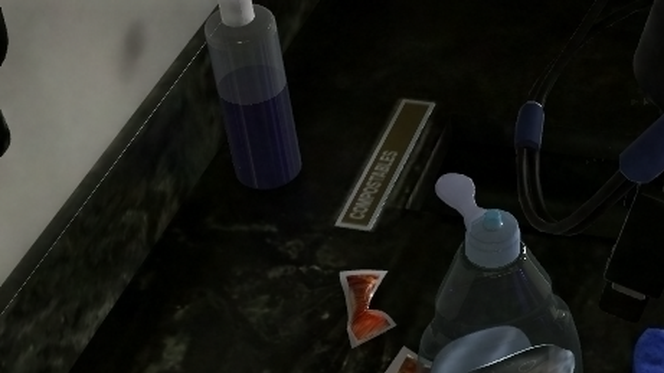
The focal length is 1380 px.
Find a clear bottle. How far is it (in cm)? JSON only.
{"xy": [262, 77], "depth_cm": 110.0}
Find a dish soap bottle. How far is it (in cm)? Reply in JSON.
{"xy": [517, 370], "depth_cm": 82.3}
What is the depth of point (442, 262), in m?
1.09
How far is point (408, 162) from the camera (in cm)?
119.4
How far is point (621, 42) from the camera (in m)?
1.31
